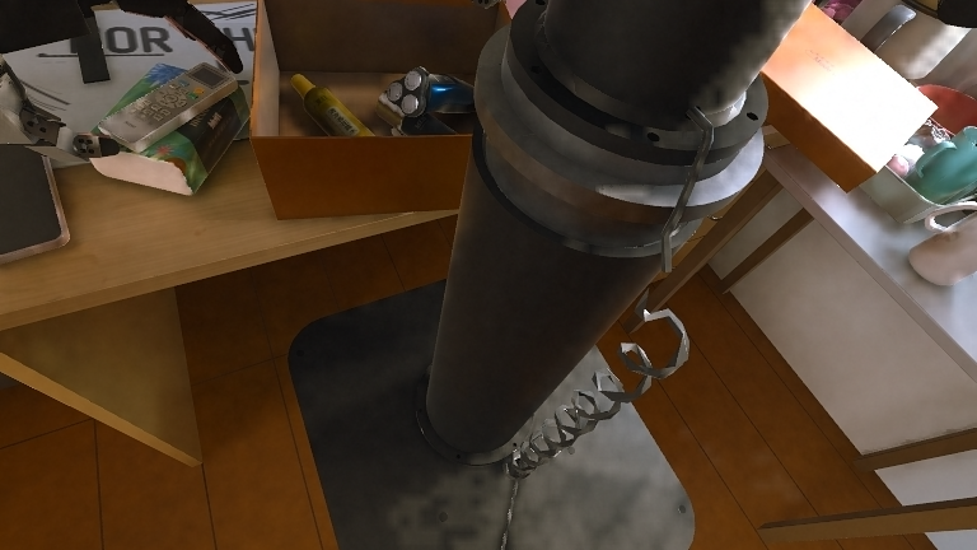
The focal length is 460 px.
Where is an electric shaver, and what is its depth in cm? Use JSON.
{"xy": [416, 96], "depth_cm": 52.9}
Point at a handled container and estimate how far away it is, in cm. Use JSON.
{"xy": [950, 259], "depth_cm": 67.8}
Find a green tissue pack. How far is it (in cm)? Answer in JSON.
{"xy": [215, 130], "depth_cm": 49.9}
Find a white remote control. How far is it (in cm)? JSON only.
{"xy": [168, 106], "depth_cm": 47.0}
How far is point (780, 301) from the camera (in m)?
1.391
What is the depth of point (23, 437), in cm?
98.6
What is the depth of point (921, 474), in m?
1.176
